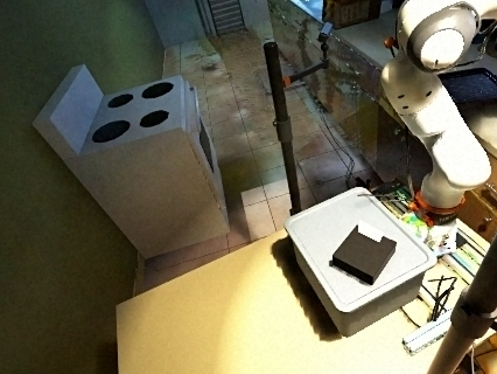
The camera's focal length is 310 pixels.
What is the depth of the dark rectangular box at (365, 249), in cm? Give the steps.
True span ≈ 14.2 cm
Opposite edges: (350, 273), (379, 230)
Span in the image = √((379 − 350)² + (273 − 230)²) = 52 px
Depth = focal length × true span / span in the image = 310 × 14.2 / 52 = 84.7 cm
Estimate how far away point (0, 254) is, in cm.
112.1
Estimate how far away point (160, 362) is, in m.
0.90
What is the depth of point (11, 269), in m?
1.14
